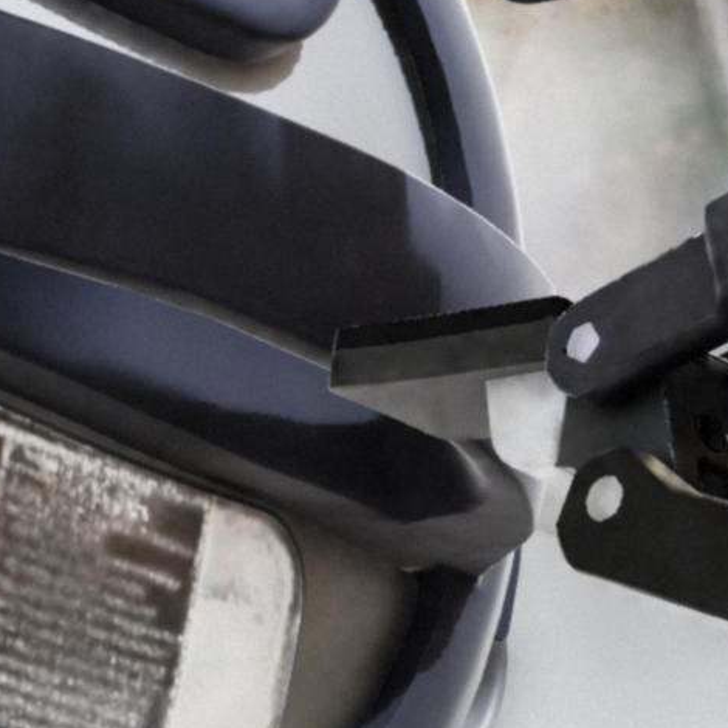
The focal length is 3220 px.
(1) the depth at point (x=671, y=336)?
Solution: 0.338 m
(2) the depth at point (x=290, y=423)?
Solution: 0.459 m
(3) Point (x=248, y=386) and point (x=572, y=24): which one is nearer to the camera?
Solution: point (x=248, y=386)
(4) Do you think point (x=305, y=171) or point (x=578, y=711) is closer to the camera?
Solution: point (x=305, y=171)
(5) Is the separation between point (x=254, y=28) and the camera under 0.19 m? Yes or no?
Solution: no
